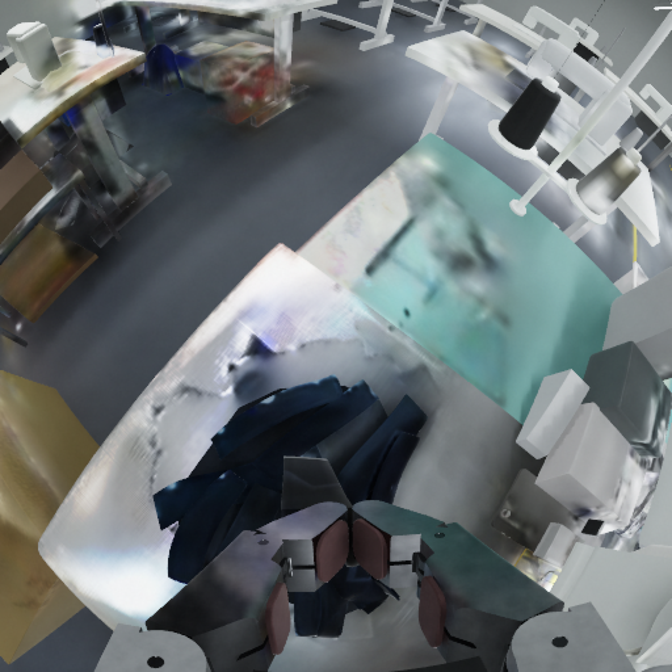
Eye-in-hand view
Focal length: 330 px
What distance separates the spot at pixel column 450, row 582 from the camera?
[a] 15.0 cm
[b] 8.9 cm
[b] 8.9 cm
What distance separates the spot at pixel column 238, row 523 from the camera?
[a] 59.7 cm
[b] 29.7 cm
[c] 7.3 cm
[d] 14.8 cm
[b] 29.7 cm
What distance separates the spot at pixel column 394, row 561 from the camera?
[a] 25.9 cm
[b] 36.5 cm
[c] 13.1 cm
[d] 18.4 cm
[c] 13.1 cm
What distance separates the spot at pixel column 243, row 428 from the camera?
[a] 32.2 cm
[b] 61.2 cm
[a] 32.2 cm
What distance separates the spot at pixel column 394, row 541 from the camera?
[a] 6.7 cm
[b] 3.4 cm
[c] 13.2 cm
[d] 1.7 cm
[c] 13.2 cm
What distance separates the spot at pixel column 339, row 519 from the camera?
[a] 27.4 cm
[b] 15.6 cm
[b] 15.6 cm
